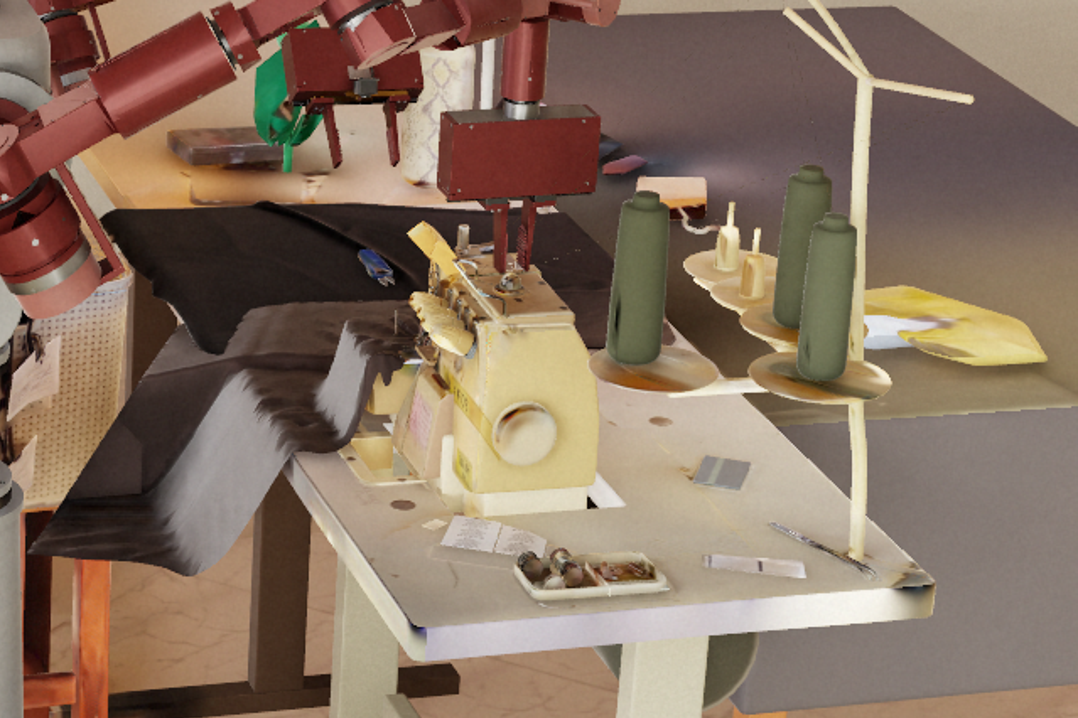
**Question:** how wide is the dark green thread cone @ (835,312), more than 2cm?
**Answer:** Yes

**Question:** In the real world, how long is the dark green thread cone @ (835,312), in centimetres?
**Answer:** About 17cm

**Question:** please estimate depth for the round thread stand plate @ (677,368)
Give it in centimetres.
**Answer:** About 355cm

